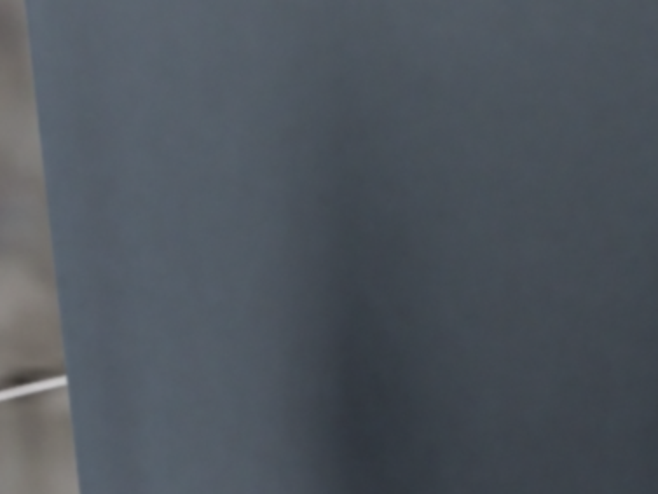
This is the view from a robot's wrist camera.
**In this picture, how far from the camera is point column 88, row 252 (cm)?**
The distance from the camera to point column 88, row 252 is 21.6 cm.

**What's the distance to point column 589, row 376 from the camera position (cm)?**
Point column 589, row 376 lies at roughly 21.8 cm from the camera.

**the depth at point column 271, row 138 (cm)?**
As far as I can tell, point column 271, row 138 is 20.7 cm from the camera.

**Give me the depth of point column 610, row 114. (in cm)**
Point column 610, row 114 lies at roughly 20.3 cm from the camera.

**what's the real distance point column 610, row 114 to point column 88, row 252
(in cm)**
The straight-line distance between point column 610, row 114 and point column 88, row 252 is 7.6 cm.

